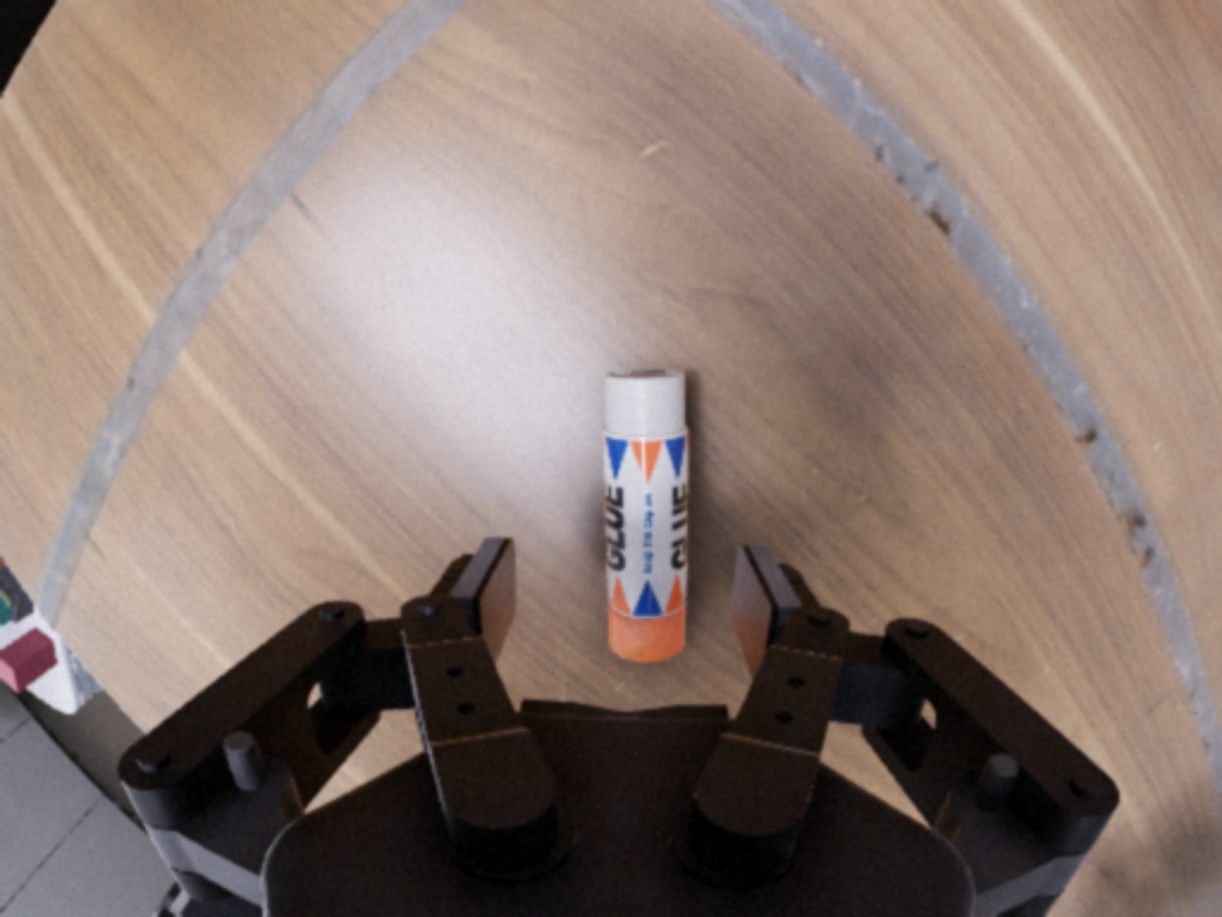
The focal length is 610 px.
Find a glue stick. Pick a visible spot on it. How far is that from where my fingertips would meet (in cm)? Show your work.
Where the fingertips would meet: at (625, 580), depth ~ 15.2 cm
Glue stick: at (640, 540), depth ~ 18.7 cm
Ahead = object depth - fingertip depth = 18.7 - 15.2 = 3.5 cm
Right of the fingertips ~ 0.6 cm
Down from the fingertips ~ -0.6 cm
Straight-line distance = sqrt(ahead**2 + right**2 + down**2) = sqrt(3.5**2 + 0.6**2 + (-0.6)**2) = 3.6 cm
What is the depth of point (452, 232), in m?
0.192
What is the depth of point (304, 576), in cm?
22.6
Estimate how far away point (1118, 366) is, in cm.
19.2
